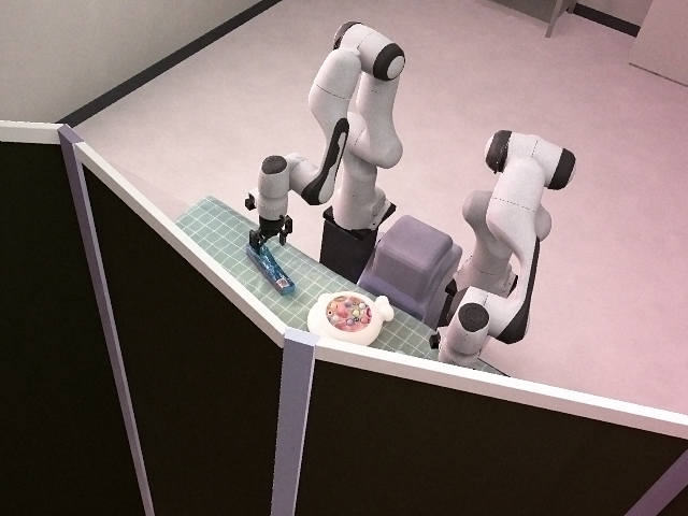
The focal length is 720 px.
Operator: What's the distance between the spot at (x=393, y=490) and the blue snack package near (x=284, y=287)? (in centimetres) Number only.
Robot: 115
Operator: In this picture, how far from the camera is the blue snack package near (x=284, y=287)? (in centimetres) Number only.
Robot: 220
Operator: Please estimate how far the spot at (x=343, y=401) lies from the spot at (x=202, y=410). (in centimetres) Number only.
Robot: 40
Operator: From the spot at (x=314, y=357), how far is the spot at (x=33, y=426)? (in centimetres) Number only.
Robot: 114
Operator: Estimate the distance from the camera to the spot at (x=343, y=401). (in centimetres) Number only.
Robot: 96
